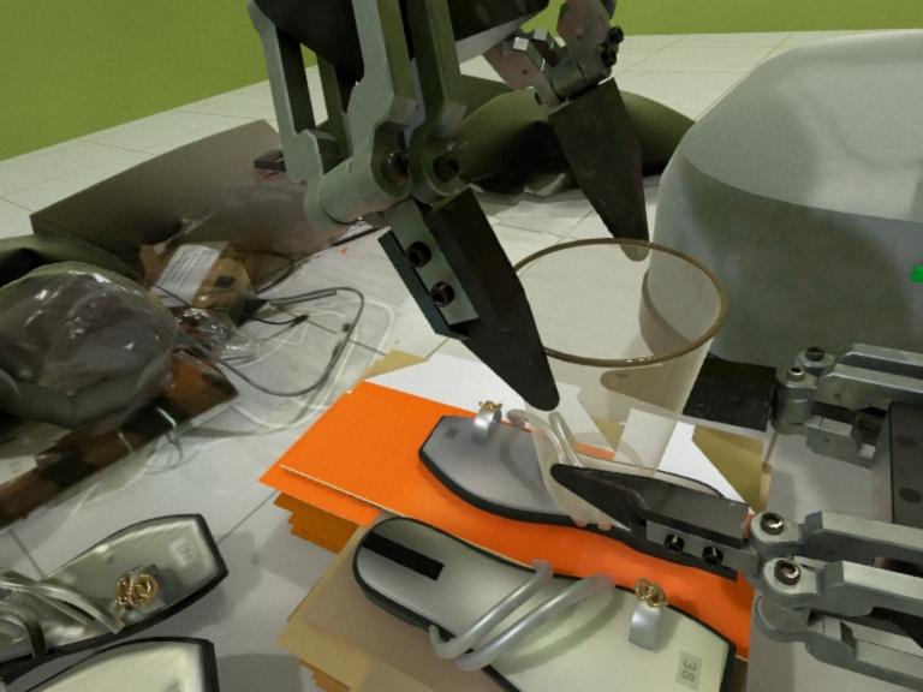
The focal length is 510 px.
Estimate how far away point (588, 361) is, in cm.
12.9
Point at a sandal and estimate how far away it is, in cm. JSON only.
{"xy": [168, 559], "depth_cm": 43.1}
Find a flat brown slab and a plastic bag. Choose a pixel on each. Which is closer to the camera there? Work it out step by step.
Flat brown slab: at (188, 379), depth ≈ 66.8 cm
Plastic bag: at (79, 341), depth ≈ 49.3 cm
Depths: 49.3 < 66.8
Closer: plastic bag
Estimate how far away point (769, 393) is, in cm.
17.2
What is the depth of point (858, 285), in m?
0.35
